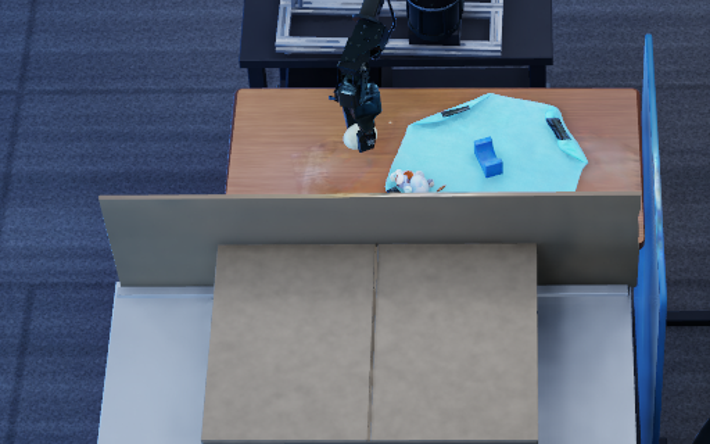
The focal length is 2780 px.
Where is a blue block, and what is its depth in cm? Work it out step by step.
Pixel: (486, 150)
Edges: (479, 139), (497, 174)
Span in the image = sqrt((497 - 479)^2 + (174 - 139)^2) = 39 px
Real span: about 6.6 cm
Depth = focal length * real span / span in the image = 2780 * 6.6 / 39 = 470.5 cm
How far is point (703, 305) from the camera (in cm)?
515.1
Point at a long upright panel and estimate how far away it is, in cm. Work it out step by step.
Pixel: (562, 236)
Edges: (108, 239), (637, 239)
Span in the image = 637 - 108 = 529 px
Real span: about 82.7 cm
Depth = focal length * real span / span in the image = 2780 * 82.7 / 529 = 434.6 cm
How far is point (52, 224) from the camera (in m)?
5.360
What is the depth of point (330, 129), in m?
4.542
